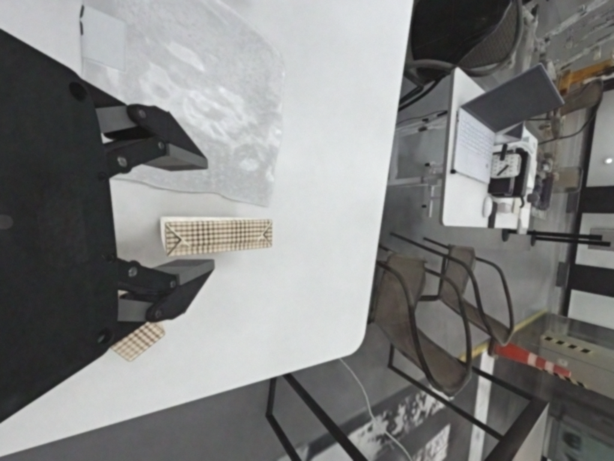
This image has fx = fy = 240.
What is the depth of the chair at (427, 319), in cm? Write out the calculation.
Physical span ≈ 64.9 cm
Edge pixels: (375, 270), (471, 361)
Span in pixels = √((471 - 375)² + (361 - 270)²) = 132 px
Distance = focal length × physical span / span in pixels = 240 × 64.9 / 132 = 118.0 cm
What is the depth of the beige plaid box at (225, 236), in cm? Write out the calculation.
Physical span ≈ 10.1 cm
Edge pixels: (161, 236), (272, 236)
Span in pixels = 272 - 161 = 111 px
Distance = focal length × physical span / span in pixels = 240 × 10.1 / 111 = 21.8 cm
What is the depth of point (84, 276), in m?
0.063
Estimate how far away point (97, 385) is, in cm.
26.4
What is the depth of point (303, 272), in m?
0.418
